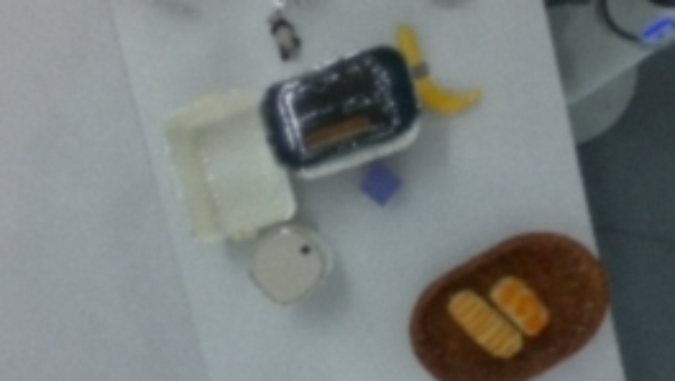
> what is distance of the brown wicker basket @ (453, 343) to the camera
I'd say 102.0 cm.
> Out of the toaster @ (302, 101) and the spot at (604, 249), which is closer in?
The toaster @ (302, 101), I think.
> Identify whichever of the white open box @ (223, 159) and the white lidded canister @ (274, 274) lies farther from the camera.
I think the white open box.
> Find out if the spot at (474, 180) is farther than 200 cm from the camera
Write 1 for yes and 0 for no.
0
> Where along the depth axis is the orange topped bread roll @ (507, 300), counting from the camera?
Looks like 96.8 cm.
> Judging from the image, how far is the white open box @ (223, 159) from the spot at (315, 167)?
Estimated: 27.8 cm.
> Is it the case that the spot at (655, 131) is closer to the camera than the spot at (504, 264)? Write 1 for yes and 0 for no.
0
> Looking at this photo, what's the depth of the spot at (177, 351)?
It's about 108.7 cm away.
